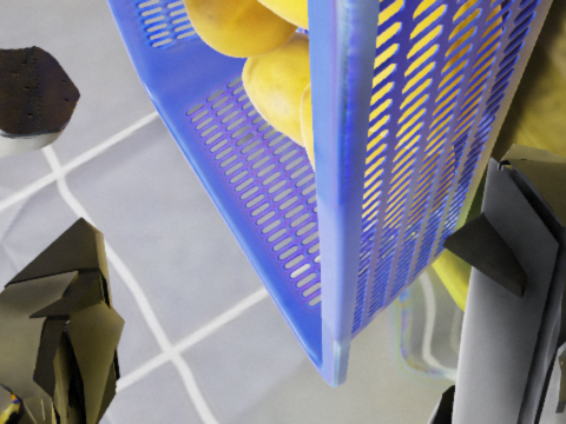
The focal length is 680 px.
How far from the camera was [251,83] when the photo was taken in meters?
0.393

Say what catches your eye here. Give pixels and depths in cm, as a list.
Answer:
- blue plastic basket (353, 74): 12.5 cm

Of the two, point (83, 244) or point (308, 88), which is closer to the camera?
point (83, 244)

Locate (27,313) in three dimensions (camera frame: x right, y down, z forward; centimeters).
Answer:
(-3.2, 1.3, 8.6)

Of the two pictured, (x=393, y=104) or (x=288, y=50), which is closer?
(x=393, y=104)

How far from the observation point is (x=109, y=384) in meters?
0.100

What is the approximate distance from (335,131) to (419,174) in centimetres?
10.8

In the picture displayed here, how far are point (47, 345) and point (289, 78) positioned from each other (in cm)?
30.9

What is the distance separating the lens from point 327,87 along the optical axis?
0.435 ft

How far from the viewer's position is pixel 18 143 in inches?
11.81

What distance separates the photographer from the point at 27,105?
30.9cm

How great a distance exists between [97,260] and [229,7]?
26.8 centimetres

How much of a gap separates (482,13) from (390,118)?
0.037m

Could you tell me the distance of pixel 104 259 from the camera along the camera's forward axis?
0.100 meters

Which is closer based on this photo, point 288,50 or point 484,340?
point 484,340

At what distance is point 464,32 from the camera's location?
0.183 metres

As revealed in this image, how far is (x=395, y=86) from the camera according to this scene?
0.175 metres

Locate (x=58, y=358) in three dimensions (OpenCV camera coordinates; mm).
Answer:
(-27, 18, 82)
